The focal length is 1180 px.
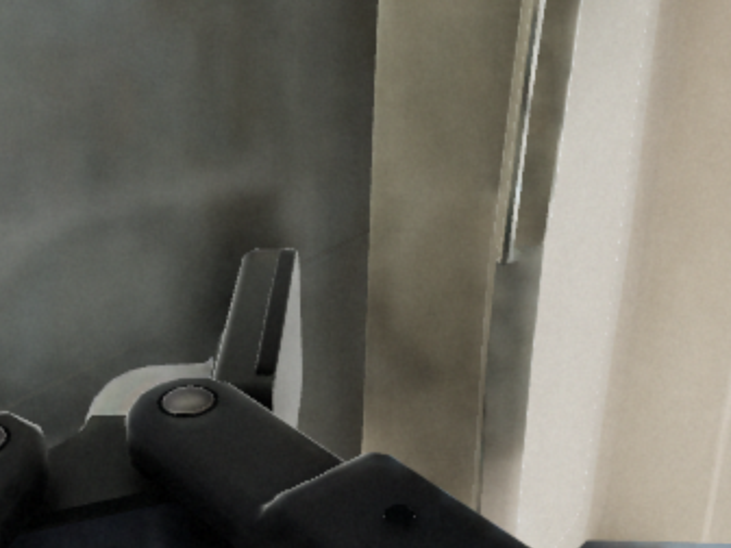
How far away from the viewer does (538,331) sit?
7.78 inches

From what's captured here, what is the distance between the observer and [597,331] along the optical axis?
226 millimetres

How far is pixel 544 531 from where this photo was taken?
229 millimetres

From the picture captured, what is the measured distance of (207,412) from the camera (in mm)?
111

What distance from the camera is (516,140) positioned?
0.327 ft

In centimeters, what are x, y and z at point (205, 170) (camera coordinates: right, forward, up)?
(-2.0, 14.6, 1.3)

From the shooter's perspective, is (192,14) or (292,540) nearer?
(292,540)

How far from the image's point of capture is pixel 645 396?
25.6 cm

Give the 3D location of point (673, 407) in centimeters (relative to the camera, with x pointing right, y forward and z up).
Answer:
(6.7, 25.5, -2.9)

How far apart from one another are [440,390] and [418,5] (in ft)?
0.145

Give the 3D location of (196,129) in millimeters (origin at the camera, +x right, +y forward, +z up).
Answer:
(-20, 142, 17)

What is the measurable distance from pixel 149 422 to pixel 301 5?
0.066 meters

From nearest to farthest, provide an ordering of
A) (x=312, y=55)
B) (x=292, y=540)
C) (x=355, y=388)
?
(x=292, y=540) → (x=312, y=55) → (x=355, y=388)

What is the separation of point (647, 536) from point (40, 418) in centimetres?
17.4

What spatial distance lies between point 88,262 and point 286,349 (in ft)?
0.079

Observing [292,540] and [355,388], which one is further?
[355,388]

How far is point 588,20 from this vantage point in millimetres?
182

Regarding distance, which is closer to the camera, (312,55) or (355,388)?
(312,55)

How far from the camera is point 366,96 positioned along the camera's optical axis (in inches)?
6.70

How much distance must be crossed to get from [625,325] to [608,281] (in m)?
0.028

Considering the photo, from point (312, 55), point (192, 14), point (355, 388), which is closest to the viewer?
point (192, 14)

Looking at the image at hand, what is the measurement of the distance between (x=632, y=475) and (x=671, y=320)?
0.129 feet

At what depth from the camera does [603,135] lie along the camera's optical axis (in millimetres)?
202
